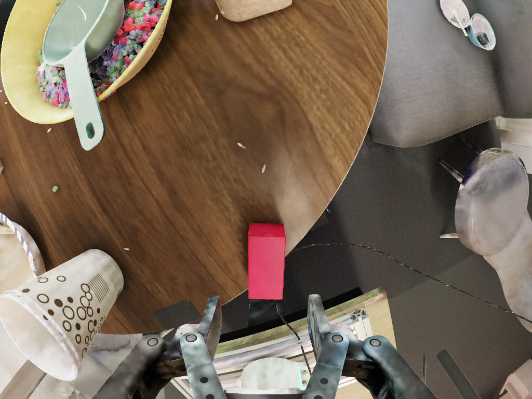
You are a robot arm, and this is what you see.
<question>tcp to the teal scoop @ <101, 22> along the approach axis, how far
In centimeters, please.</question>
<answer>1.0 centimeters.</answer>
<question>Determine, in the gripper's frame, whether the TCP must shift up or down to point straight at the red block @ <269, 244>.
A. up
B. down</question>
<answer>A. up</answer>
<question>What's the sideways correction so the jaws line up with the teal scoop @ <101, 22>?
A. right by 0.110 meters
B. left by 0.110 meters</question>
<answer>B. left by 0.110 meters</answer>
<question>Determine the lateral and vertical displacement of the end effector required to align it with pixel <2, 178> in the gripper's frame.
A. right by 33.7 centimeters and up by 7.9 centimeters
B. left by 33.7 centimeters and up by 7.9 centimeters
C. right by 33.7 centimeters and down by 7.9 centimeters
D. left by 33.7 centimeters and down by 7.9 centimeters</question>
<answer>B. left by 33.7 centimeters and up by 7.9 centimeters</answer>
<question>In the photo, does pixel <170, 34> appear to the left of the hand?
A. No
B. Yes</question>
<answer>B. Yes</answer>
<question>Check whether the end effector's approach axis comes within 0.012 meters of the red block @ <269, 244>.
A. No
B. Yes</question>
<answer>A. No</answer>
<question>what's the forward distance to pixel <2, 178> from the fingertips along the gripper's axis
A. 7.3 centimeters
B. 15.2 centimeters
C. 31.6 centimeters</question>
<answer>A. 7.3 centimeters</answer>
